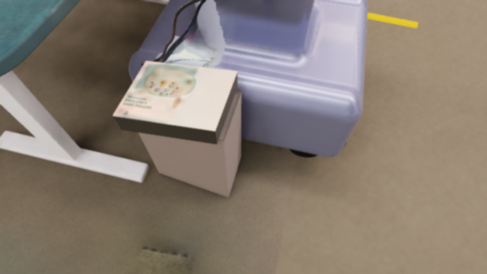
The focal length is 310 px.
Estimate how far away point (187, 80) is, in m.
0.797
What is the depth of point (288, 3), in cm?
79.1
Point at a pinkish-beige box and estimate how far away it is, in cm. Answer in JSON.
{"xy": [173, 162], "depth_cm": 100.1}
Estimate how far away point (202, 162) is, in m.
0.920
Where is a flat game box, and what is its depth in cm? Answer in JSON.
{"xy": [191, 92], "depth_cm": 77.5}
